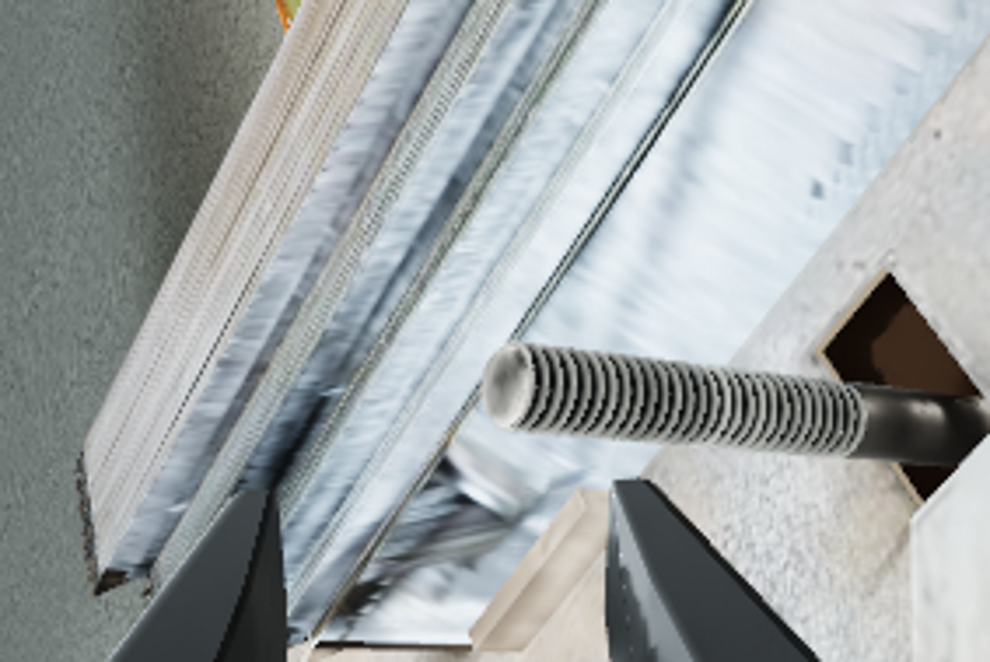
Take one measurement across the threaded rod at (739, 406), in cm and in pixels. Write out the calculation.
True size: about 1.2 cm
Opposite edges: (735, 451), (744, 368)
Apparent size = sqrt((744 - 735)^2 + (451 - 368)^2) = 83 px
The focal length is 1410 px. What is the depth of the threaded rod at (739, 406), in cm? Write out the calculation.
Distance = focal length * true size / apparent size = 1410 * 1.2 / 83 = 20.4 cm
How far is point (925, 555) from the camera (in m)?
0.210
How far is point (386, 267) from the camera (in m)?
0.247
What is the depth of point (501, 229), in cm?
23.8
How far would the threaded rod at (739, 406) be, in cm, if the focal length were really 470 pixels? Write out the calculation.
Distance = focal length * true size / apparent size = 470 * 1.2 / 83 = 6.8 cm
